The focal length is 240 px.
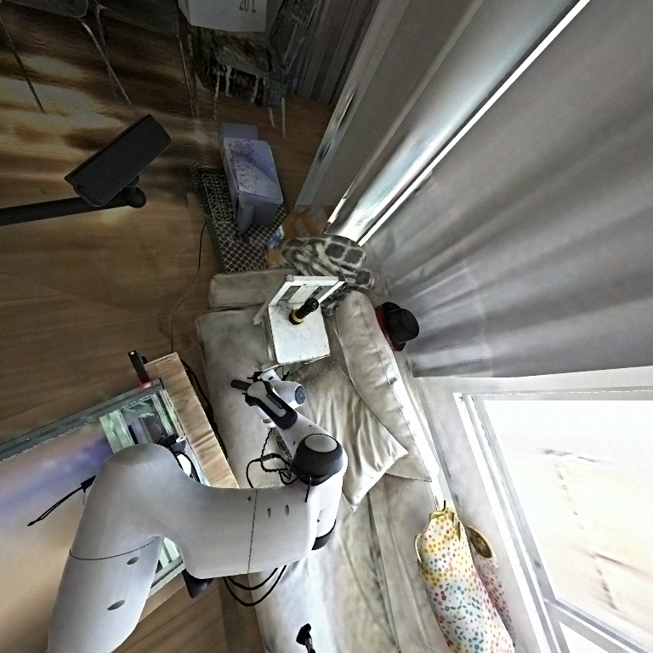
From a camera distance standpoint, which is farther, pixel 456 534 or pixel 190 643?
pixel 190 643

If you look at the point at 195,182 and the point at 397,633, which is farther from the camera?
the point at 195,182

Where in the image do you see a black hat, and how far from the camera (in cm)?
(400, 327), 113.0 cm

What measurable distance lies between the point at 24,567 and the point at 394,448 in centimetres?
112.8

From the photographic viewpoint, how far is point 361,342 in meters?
1.16

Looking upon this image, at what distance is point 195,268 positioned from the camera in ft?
5.33

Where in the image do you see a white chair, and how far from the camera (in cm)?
(296,345), 105.6 cm

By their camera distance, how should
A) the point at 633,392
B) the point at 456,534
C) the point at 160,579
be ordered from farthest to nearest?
1. the point at 456,534
2. the point at 633,392
3. the point at 160,579

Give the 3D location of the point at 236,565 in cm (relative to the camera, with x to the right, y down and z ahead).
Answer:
(-13.1, 35.0, 34.5)

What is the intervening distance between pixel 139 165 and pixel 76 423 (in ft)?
2.19

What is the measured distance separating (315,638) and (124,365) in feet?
5.16

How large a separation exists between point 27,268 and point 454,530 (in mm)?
2437

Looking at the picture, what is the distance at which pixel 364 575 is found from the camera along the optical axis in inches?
47.06

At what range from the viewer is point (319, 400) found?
1140 millimetres

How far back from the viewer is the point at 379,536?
124.1 centimetres

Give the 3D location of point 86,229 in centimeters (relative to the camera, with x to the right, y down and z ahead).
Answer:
(-144.4, -58.0, 141.9)

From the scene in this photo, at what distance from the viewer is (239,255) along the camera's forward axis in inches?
69.97

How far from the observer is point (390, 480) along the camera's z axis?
47.73 inches

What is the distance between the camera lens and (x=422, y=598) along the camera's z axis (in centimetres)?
106.9
